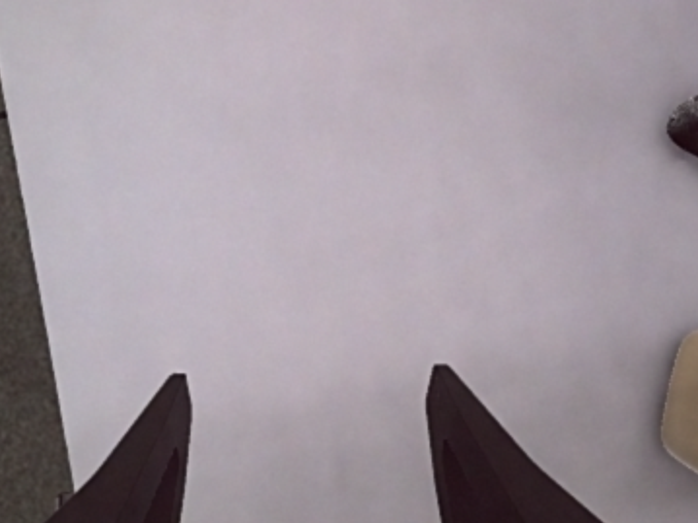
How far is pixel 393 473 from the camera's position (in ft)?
1.16

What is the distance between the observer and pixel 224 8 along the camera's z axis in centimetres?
34.9

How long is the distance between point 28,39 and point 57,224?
12.7 centimetres

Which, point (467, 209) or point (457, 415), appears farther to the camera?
point (467, 209)

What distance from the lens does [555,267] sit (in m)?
0.35

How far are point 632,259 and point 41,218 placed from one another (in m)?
0.38

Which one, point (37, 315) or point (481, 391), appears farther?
point (37, 315)

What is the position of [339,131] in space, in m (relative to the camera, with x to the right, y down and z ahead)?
(-0.007, -0.084, 0.351)

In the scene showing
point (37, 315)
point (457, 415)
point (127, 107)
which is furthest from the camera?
point (37, 315)

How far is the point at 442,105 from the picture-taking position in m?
0.35

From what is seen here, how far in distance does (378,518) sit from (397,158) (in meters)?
0.23

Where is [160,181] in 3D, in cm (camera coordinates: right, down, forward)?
(-12.4, -5.3, 34.9)

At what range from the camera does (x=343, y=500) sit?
0.35 metres

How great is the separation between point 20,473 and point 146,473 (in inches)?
43.34

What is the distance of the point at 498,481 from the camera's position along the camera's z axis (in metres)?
0.09

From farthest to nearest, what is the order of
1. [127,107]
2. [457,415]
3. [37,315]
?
[37,315] > [127,107] > [457,415]

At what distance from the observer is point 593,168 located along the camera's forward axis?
35.3 centimetres

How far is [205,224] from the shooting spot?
13.77 inches

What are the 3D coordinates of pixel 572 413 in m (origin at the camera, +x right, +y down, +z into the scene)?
(0.135, 0.092, 0.353)

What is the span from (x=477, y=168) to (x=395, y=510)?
0.22 meters

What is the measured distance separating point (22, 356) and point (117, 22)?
0.83m

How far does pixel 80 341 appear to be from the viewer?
0.35 meters
